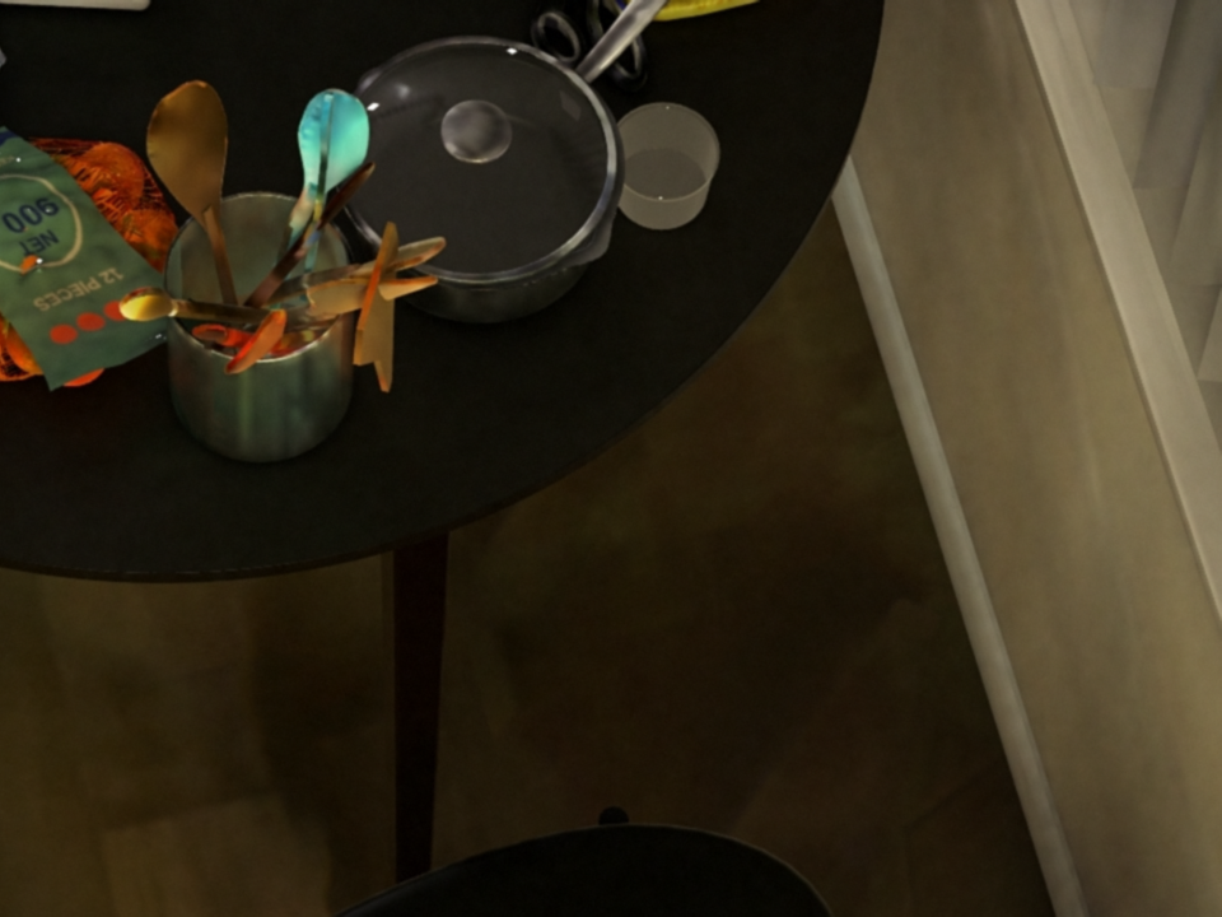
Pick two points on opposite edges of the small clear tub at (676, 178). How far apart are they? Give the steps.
Physical size ≈ 9.1 cm
Edge pixels: (667, 103), (669, 228)
Size in pixels = √((669 − 667)² + (228 − 103)²) = 125 px
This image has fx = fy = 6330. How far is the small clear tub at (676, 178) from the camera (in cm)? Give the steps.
Distance from the camera = focal length × physical size / size in pixels = 6330 × 9.1 / 125 = 460.8 cm
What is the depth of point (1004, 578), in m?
5.116
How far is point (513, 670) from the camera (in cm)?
523.2
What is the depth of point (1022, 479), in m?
4.971
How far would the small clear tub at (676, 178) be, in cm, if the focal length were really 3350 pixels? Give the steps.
Distance from the camera = focal length × physical size / size in pixels = 3350 × 9.1 / 125 = 243.9 cm
